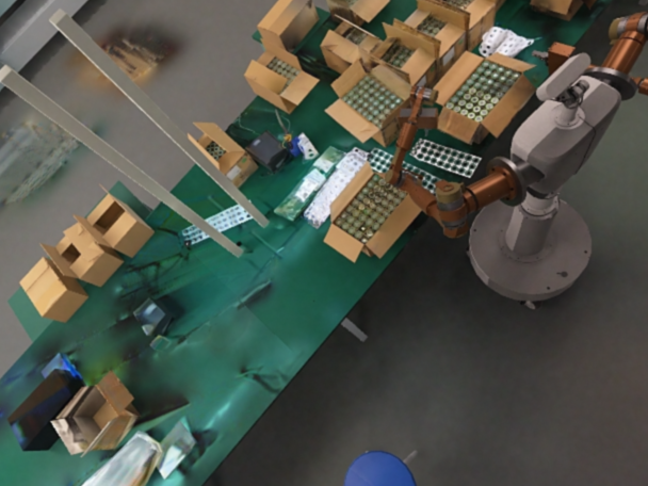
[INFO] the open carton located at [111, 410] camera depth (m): 2.1
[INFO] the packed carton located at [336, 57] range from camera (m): 2.3
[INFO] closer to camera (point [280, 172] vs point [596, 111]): point [596, 111]
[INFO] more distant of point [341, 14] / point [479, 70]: point [341, 14]
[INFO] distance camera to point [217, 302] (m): 2.2
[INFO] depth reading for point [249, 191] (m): 2.4
